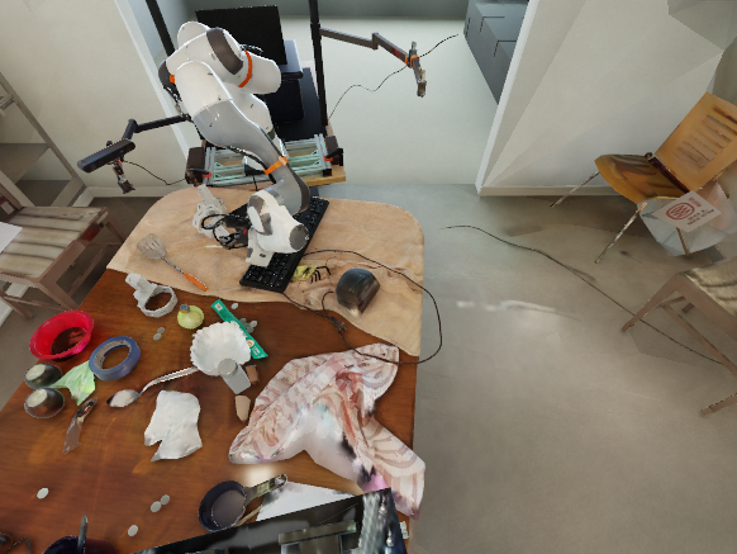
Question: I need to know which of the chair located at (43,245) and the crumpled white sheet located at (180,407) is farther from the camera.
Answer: The chair is further.

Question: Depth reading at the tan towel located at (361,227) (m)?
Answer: Looks like 1.3 m.

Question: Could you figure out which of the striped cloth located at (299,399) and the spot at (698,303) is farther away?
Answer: That's the spot at (698,303).

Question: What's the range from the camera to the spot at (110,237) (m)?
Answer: The camera is 2.3 m from the spot at (110,237).

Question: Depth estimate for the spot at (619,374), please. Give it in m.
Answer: 1.8 m from the camera.

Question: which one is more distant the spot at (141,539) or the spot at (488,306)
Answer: The spot at (488,306) is farther.

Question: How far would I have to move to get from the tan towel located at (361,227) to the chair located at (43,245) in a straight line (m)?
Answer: They're about 1.5 m apart.

